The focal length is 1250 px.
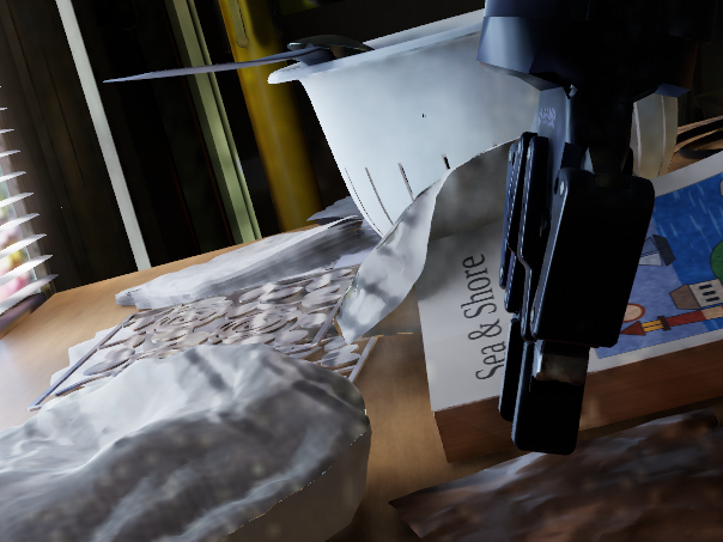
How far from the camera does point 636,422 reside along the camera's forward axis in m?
0.478

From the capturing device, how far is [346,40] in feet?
2.543

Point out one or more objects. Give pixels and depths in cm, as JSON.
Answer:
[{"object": "spatula", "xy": [309, 54], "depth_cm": 68.9}, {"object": "white crumpled cloth", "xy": [120, 505], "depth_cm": 42.1}]

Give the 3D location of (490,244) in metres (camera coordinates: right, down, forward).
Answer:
(0.060, -0.012, 0.580)

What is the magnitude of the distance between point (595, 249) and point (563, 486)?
0.090 meters

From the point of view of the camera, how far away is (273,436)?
1.477 feet

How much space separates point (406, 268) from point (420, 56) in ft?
0.479

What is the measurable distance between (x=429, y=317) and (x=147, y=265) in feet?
3.881

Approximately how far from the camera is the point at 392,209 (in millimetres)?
722

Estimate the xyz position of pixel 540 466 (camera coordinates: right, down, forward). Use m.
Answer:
(0.063, 0.069, 0.446)

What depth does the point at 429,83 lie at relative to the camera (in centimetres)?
66.8

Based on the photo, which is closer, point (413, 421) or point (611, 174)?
point (611, 174)

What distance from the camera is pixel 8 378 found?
0.877 meters

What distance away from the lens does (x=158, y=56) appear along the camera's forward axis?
2336mm

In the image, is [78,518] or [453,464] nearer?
[78,518]

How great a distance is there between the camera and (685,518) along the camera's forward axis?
37.4 cm

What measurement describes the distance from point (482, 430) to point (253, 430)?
0.093m

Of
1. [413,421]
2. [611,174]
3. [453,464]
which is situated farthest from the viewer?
[413,421]
